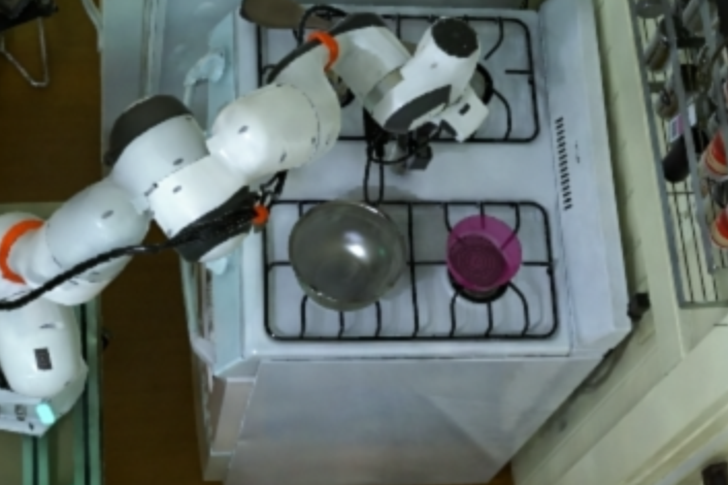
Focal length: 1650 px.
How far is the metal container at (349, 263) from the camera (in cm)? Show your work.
Physical size ≈ 17.6 cm
Edge pixels: (305, 293), (385, 212)
Apparent size = √((385 − 305)² + (293 − 212)²) = 114 px
Depth = focal length × physical size / apparent size = 1650 × 17.6 / 114 = 254.7 cm
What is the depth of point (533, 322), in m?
2.620
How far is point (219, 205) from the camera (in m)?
1.991
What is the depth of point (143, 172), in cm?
199.8
